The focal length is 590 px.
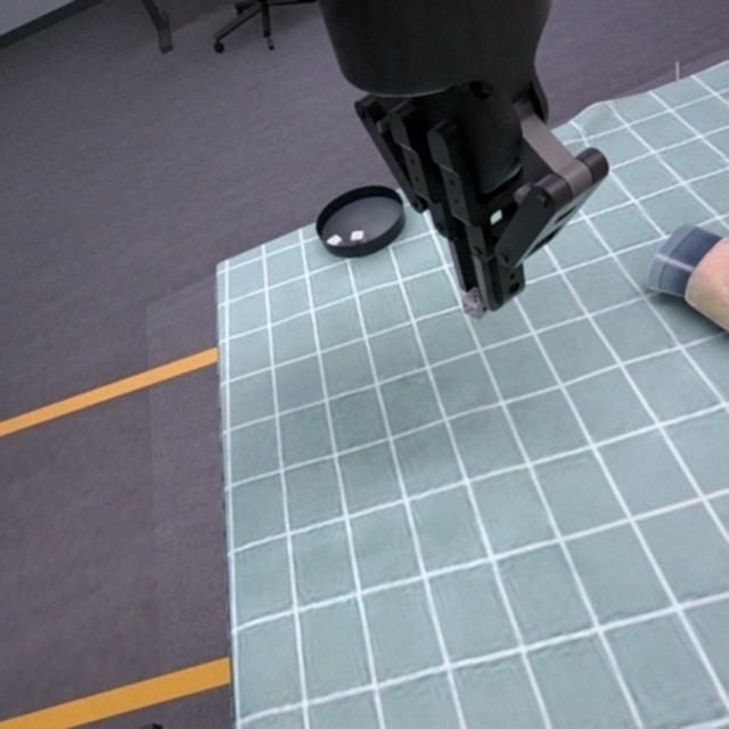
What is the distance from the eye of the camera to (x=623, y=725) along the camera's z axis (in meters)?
0.264

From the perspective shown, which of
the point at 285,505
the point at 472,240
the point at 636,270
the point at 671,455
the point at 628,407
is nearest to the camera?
the point at 472,240

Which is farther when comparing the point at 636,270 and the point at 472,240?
the point at 636,270

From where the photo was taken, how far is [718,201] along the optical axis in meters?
0.435

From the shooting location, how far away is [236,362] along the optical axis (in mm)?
483

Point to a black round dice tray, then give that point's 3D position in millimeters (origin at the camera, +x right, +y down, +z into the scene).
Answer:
(365, 215), at (1, -139, 547)

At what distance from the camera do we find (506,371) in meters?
0.398

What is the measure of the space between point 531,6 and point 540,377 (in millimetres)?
251

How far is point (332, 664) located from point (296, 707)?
2.7 centimetres

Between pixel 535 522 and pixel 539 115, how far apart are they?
222 millimetres

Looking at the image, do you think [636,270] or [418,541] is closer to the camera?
[418,541]

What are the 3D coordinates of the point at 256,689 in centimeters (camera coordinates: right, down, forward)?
(-5.9, 17.8, 32.0)

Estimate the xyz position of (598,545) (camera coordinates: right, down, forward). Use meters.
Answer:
(0.125, 0.097, 0.314)

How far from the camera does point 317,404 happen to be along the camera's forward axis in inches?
16.93

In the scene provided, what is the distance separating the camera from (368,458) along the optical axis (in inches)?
15.32

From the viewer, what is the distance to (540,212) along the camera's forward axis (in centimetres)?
20.0

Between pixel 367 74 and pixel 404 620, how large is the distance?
0.879ft

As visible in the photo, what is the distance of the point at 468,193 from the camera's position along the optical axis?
0.748 feet
